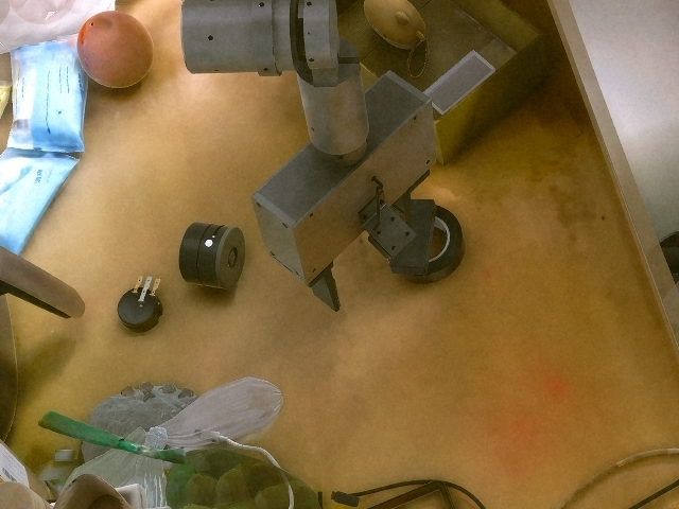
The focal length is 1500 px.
**Question:** What's the depth to the black tape roll at (441, 262)? Tell me briefly.
**Answer:** 4.2 feet from the camera.

**Question:** Could you check if the surface at (503, 58) is closer to the camera than 9.9 feet? True or false?
**Answer:** true

**Question:** How far off is the yellow oval pouch at (404, 23) from whoever took this picture? Tell me briefly.
**Answer:** The camera is 4.4 feet from the yellow oval pouch at (404, 23).

**Question:** Which is the more distant of the black round component at (136, 311) and the surface at (102, 508)? Tell me briefly.
**Answer:** It's the black round component at (136, 311).

**Question:** The surface at (351, 36) closer than 2 feet to the lens? True or false?
**Answer:** false

**Question:** Camera distance of the blue wipes pack at (61, 76)? Tell me briefly.
**Answer:** 4.7 feet, roughly.

